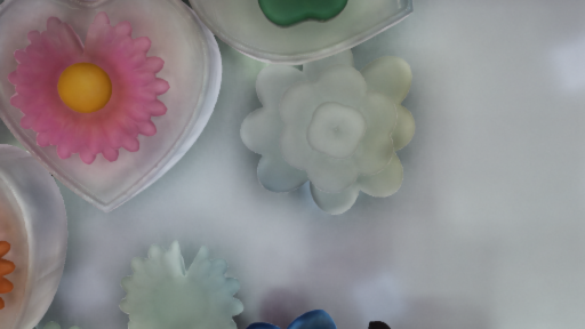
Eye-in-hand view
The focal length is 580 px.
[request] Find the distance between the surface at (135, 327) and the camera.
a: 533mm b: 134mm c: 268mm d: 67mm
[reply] b
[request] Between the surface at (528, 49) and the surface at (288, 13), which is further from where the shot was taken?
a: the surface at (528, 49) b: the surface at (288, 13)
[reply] a
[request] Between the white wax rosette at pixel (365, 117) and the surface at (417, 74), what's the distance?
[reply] 18mm.
